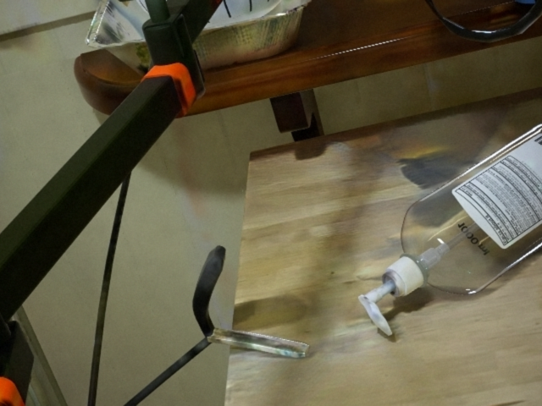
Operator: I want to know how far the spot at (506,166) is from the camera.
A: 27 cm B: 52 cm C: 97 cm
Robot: C: 97 cm
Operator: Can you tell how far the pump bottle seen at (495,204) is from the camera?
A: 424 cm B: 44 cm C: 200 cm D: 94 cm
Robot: D: 94 cm
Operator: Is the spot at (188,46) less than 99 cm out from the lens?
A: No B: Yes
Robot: B: Yes
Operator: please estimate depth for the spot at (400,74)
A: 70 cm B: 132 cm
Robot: B: 132 cm
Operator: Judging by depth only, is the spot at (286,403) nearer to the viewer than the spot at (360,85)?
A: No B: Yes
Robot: B: Yes
